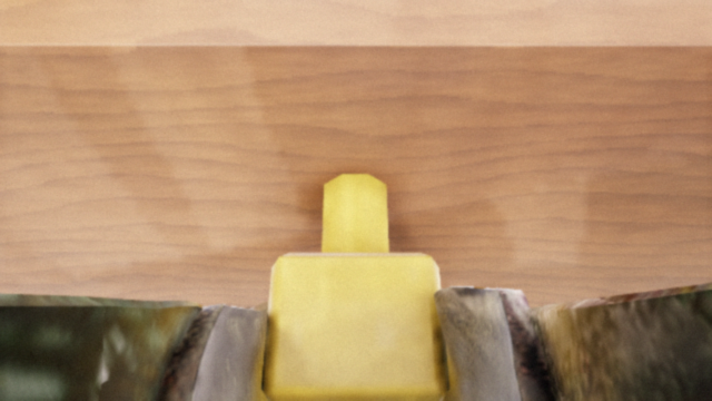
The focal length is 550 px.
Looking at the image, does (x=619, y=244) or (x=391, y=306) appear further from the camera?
(x=619, y=244)

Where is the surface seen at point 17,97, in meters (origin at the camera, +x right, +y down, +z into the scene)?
(-0.039, -0.012, 0.063)

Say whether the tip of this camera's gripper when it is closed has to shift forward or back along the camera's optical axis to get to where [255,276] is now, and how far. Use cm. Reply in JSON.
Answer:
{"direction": "forward", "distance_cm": 2.4}

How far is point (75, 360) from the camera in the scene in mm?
24

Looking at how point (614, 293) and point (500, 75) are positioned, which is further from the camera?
point (614, 293)

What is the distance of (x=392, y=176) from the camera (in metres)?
0.077

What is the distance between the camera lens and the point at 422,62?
0.059 metres

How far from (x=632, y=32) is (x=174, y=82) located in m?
0.050

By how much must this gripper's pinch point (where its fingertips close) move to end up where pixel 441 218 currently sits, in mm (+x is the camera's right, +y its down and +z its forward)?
(14, -11, 5)

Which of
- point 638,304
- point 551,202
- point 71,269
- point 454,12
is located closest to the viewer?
point 638,304

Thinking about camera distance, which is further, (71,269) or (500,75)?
(71,269)

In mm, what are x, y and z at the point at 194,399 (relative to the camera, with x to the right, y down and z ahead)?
(-11, 13, 36)

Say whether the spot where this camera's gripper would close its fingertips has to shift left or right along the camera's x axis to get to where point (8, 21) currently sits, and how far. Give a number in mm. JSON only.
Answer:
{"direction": "left", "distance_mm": 37}

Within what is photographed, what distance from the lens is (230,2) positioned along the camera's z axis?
0.060 m

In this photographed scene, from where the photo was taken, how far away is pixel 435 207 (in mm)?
84

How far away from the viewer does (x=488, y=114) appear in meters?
0.066

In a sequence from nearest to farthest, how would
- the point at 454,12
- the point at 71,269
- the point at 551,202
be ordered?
the point at 454,12, the point at 551,202, the point at 71,269

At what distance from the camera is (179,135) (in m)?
0.069

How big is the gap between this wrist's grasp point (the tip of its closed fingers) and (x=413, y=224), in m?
0.015

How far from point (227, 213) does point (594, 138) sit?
5.4cm

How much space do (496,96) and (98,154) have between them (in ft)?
0.170

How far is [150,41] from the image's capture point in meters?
0.057

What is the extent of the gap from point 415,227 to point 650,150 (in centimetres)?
3.6

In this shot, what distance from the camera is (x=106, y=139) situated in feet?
0.230

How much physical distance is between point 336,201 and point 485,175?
0.021m

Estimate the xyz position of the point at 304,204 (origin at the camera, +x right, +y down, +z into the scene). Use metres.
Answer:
(-0.008, 0.001, 0.083)

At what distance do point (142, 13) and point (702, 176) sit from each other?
76 mm
